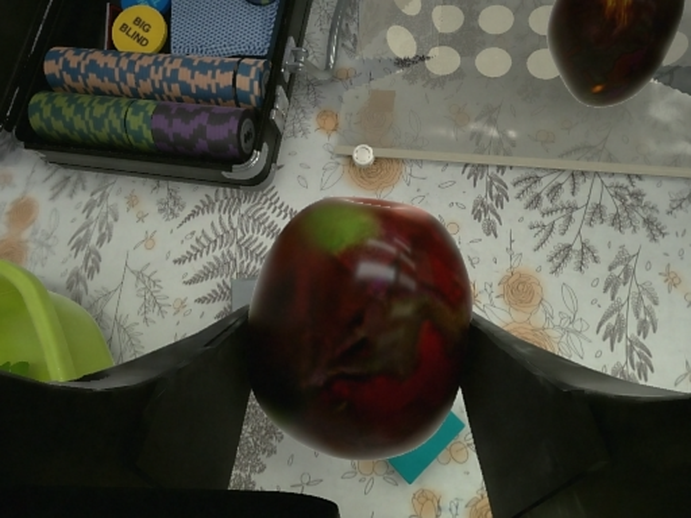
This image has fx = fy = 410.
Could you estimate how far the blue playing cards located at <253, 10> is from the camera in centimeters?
34 cm
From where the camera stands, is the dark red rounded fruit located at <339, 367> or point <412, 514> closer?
The dark red rounded fruit located at <339, 367>
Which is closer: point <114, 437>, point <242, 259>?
Point <114, 437>
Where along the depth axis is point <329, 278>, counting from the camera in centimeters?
11 cm
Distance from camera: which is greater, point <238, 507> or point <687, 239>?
Point <687, 239>
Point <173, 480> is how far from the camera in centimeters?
8 cm
